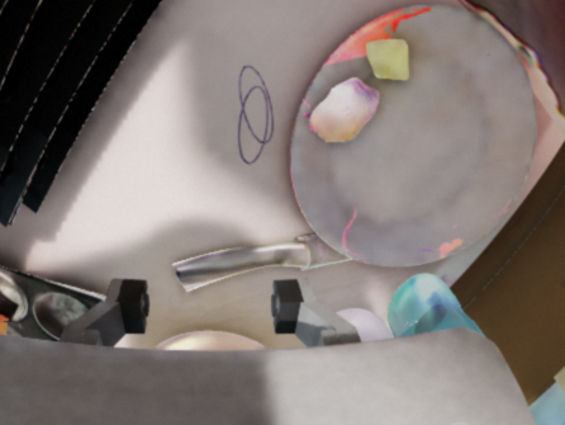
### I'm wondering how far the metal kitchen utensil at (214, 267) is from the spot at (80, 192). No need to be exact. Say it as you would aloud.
fourteen centimetres

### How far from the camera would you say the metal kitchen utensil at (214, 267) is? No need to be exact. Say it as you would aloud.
thirty-four centimetres

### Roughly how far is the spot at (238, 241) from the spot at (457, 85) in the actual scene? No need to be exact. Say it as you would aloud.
twenty-four centimetres

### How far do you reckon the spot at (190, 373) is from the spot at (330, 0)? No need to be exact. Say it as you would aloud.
twenty-eight centimetres

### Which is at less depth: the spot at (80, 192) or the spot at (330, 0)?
the spot at (330, 0)

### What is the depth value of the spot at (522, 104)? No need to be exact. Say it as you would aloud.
twenty-nine centimetres

